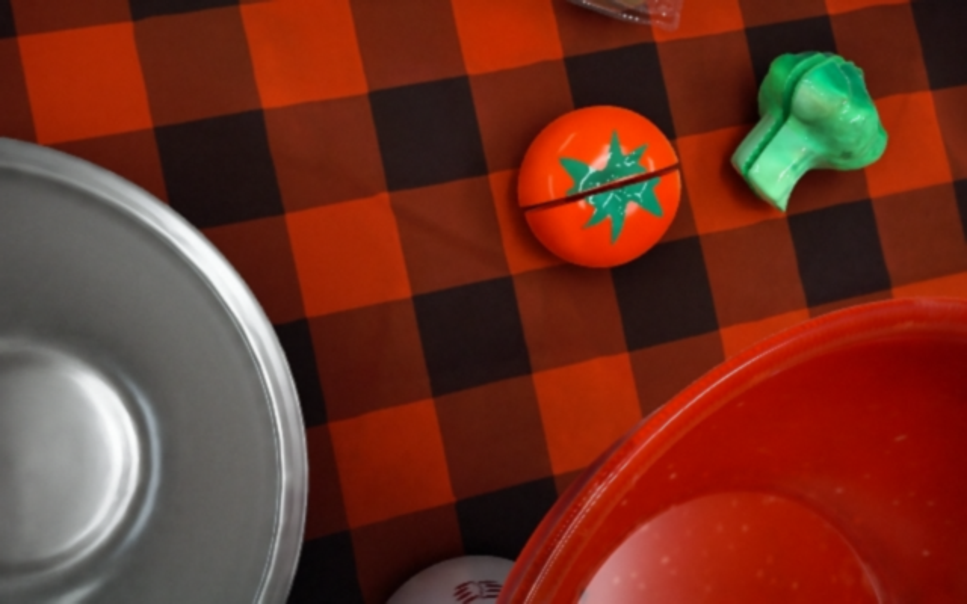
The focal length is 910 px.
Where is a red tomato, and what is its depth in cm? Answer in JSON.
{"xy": [586, 228], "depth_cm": 32.5}
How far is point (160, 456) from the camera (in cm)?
32.8
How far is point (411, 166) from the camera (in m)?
0.356
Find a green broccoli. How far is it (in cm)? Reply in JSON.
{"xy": [846, 141], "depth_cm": 33.9}
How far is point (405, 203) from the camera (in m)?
0.355
